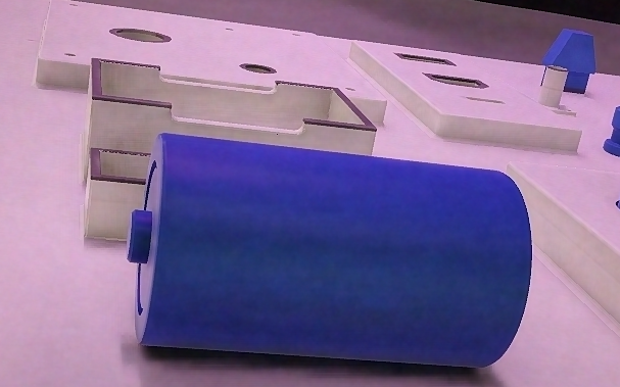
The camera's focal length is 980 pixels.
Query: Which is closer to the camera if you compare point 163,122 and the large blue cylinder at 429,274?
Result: the large blue cylinder at 429,274
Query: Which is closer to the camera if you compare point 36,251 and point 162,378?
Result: point 162,378
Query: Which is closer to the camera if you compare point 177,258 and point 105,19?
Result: point 177,258
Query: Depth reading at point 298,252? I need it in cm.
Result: 14.2 cm
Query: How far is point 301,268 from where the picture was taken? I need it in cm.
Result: 14.2 cm
